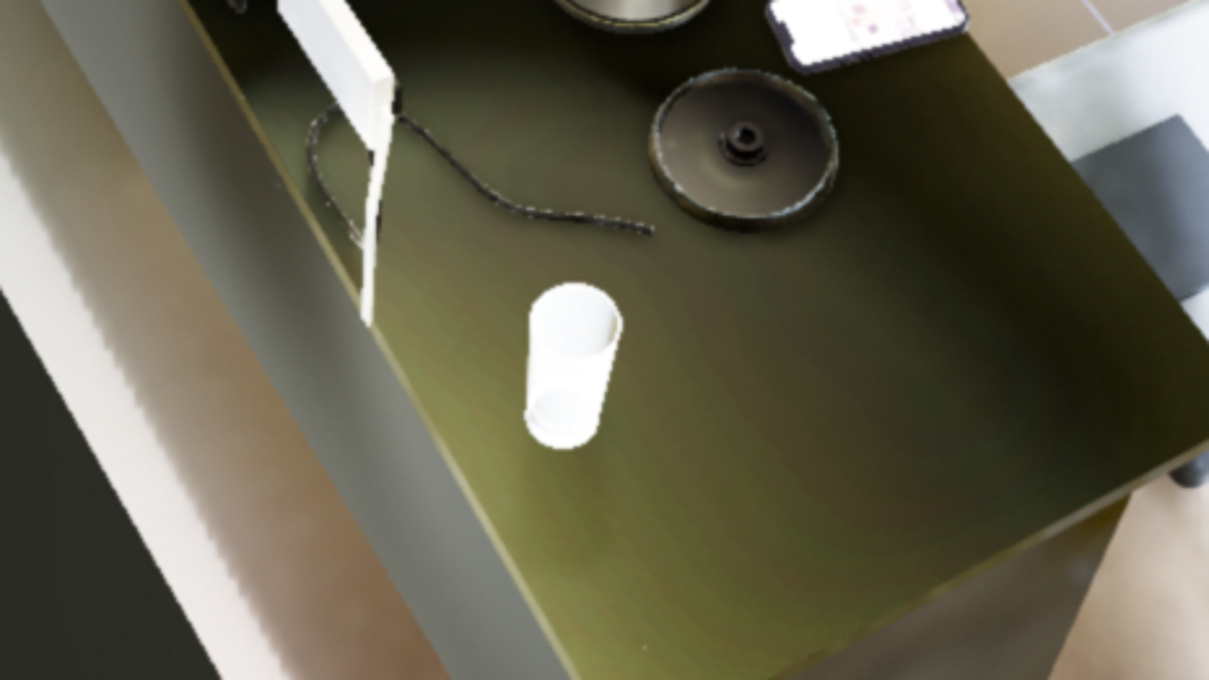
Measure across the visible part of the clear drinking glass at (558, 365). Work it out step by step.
Physical size: about 6.1 cm
Edges: (529, 364), (612, 367)
Apparent size = sqrt((612 - 529)^2 + (367 - 364)^2) = 83 px
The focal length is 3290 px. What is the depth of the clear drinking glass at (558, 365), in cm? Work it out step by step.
Depth = focal length * physical size / apparent size = 3290 * 6.1 / 83 = 241.8 cm
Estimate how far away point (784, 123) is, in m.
2.67
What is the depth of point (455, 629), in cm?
287.7
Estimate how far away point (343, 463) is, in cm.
299.4
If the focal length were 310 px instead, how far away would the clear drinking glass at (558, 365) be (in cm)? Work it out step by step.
Depth = focal length * physical size / apparent size = 310 * 6.1 / 83 = 22.8 cm
